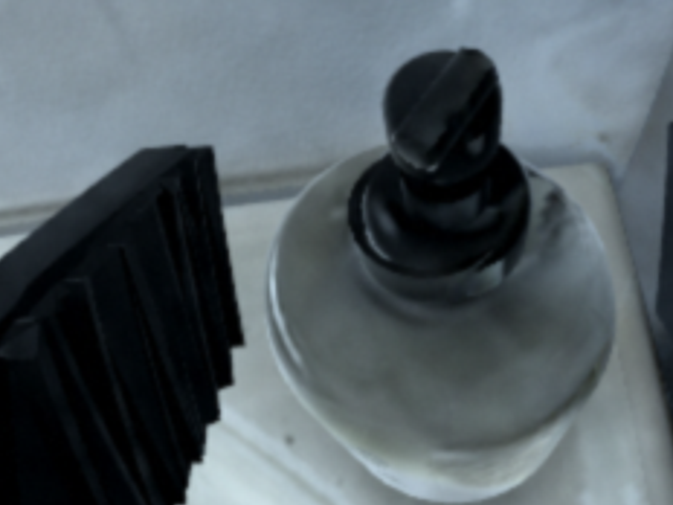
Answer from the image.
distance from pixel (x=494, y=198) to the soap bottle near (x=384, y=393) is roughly 38 mm
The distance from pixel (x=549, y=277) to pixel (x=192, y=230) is 66 mm.
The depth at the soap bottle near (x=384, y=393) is 114 mm.
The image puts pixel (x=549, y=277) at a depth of 113 mm.
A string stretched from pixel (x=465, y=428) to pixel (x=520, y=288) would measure 26 mm.
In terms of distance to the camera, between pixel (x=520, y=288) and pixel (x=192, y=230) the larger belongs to pixel (x=520, y=288).
